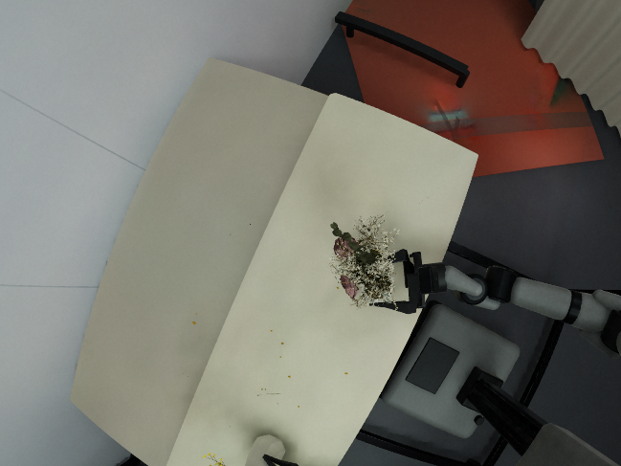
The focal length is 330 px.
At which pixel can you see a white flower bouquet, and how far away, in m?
(358, 255), 0.394 m

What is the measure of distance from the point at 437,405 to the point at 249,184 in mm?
1126

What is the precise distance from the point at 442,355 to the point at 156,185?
1.175 m

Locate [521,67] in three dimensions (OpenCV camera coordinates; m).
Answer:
(1.257, -0.978, 1.490)

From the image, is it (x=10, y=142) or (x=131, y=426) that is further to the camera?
(x=131, y=426)

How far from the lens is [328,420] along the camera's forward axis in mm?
654

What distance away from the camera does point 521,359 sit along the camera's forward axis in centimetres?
130.3

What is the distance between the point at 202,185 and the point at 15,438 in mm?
1030

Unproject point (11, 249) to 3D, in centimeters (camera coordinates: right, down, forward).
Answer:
(-64.9, 3.5, 50.4)

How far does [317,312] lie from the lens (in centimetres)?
69.2

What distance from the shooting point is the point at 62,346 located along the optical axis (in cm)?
75.2

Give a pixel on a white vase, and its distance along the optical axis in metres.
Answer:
(273, 449), 0.601 metres

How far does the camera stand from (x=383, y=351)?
2.175ft

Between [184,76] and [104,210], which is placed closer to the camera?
[104,210]

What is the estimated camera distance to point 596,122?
4.567 ft

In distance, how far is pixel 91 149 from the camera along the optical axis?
2.085 feet

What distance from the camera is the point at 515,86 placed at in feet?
4.858

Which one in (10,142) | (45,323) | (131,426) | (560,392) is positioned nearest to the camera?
(10,142)

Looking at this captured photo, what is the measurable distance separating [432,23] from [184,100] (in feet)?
5.249
